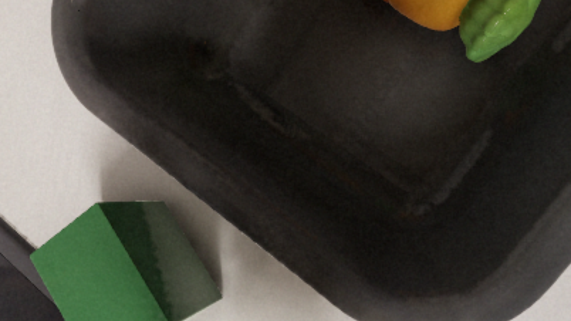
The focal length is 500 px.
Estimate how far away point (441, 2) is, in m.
0.167
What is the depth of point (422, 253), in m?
0.168
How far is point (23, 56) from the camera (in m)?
0.180
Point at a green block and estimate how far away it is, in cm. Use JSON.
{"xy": [91, 273], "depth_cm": 13.0}
